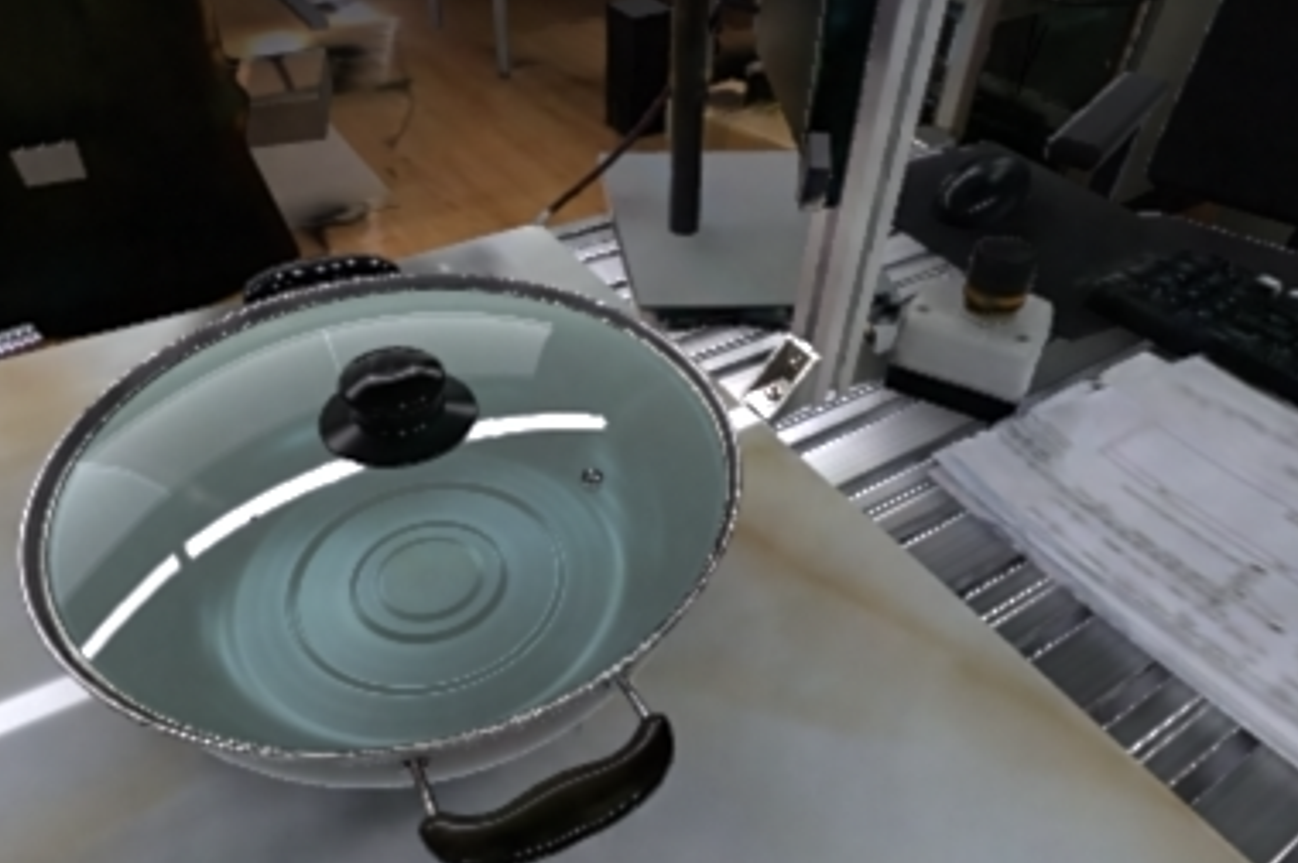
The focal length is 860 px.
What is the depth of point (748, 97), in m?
1.825
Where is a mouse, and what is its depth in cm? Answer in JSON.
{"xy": [1001, 196], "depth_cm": 67.0}
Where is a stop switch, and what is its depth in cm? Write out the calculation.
Position in the image: (1005, 330)
Edge pixels: (946, 410), (1004, 237)
Apparent size = sqrt((1004 - 946)**2 + (410 - 237)**2) = 182 px
Real size ~ 10.2 cm
Distance = focal length * real size / apparent size = 860 * 10.2 / 182 = 48.2 cm
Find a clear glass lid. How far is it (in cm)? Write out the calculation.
Position in the image: (255, 498)
Edge pixels: (41, 587), (729, 450)
Apparent size = sqrt((729 - 41)**2 + (587 - 450)**2) = 702 px
Real size ~ 25.6 cm
Distance = focal length * real size / apparent size = 860 * 25.6 / 702 = 31.4 cm
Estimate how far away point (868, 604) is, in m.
0.406
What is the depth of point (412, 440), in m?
0.322
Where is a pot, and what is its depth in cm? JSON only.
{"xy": [522, 823], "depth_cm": 24.2}
